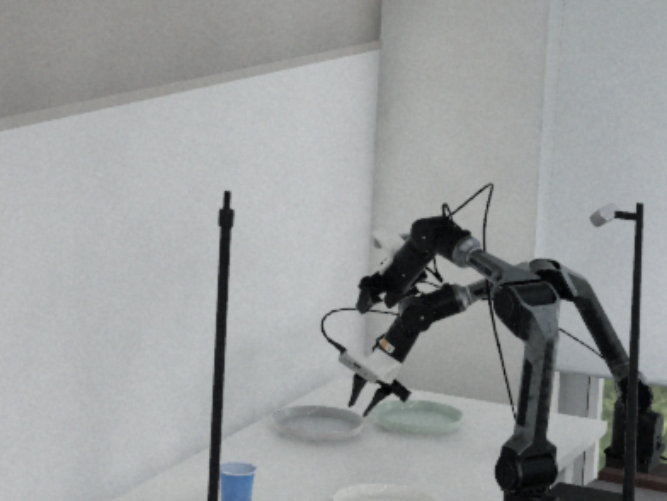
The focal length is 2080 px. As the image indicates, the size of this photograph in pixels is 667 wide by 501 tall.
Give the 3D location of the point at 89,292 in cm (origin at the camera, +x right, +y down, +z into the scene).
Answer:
(-41.1, 7.0, 349.2)

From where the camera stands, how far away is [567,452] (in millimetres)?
4066

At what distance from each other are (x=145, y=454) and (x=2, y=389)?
0.530 meters

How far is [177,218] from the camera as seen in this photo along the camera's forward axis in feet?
12.314

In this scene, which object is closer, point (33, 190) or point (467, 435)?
point (33, 190)

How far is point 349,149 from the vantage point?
4.432 meters

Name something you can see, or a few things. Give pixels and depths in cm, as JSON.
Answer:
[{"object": "grey oval dish", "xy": [291, 420], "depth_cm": 417.7}, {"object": "blue cup", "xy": [232, 481], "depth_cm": 357.5}, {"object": "green oval dish", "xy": [399, 411], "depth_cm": 427.5}]

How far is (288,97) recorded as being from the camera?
4.120 metres

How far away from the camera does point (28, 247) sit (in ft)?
10.813

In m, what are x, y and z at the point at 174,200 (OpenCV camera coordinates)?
(-0.285, -0.090, 3.732)

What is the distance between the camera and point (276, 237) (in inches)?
163.41

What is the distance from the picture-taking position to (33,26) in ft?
10.599

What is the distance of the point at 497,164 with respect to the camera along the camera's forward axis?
444.9 cm

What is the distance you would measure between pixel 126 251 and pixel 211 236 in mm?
322

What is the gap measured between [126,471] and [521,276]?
790 millimetres

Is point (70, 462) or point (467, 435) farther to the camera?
point (467, 435)

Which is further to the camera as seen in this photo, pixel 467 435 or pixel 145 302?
pixel 467 435

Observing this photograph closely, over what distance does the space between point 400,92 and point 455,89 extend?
0.410 feet
